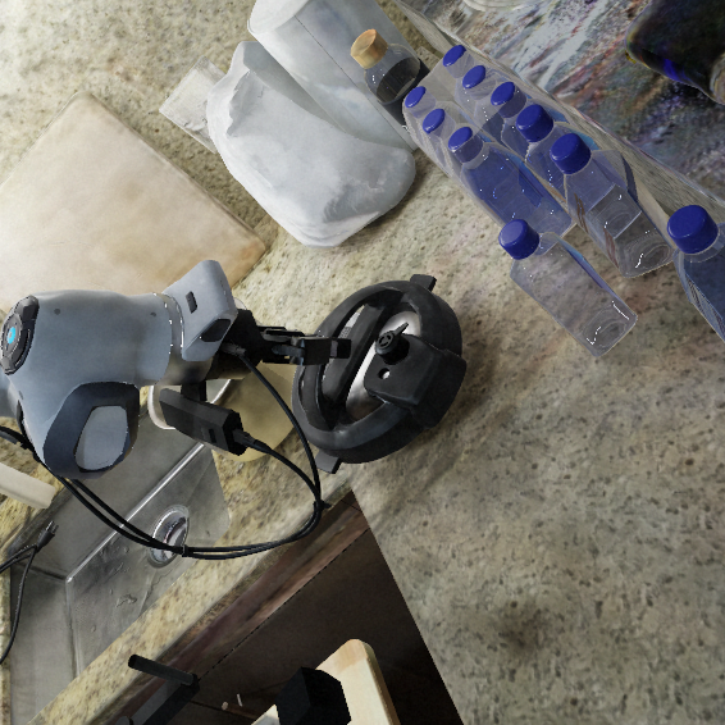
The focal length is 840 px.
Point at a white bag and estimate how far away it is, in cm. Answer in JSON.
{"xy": [296, 164], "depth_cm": 116.0}
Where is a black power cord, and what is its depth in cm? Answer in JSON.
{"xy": [48, 533], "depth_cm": 147.4}
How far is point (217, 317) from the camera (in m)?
0.754
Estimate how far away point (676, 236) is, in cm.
63.4
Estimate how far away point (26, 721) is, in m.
1.320
